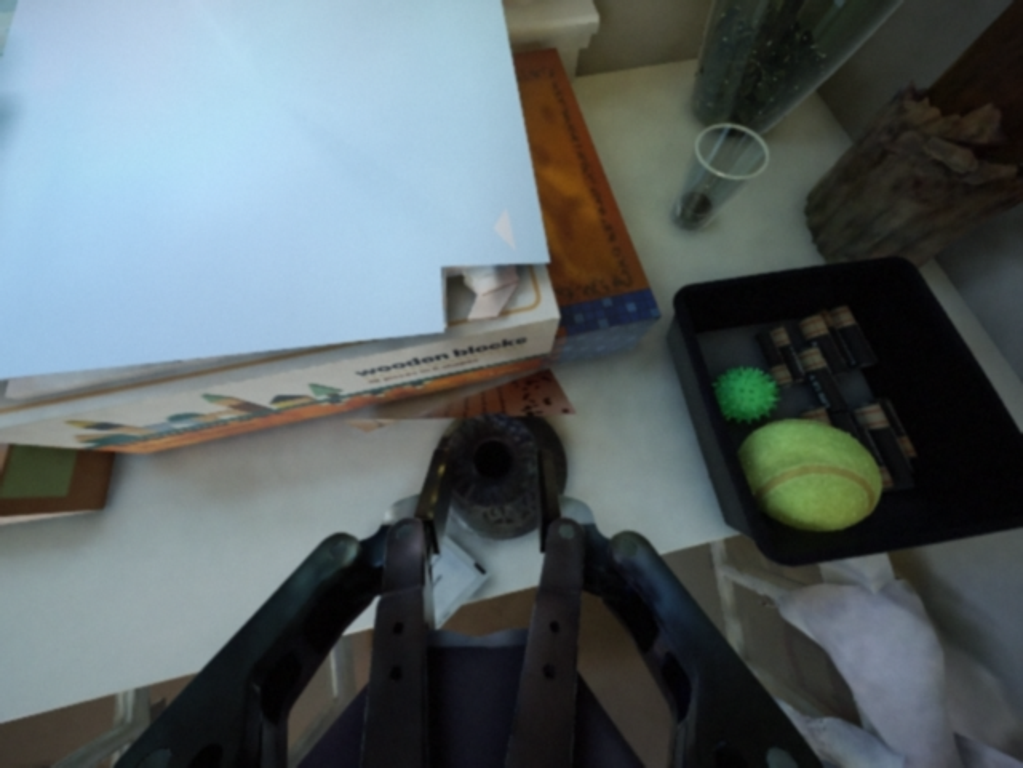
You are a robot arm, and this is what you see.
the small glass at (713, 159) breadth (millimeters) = 47
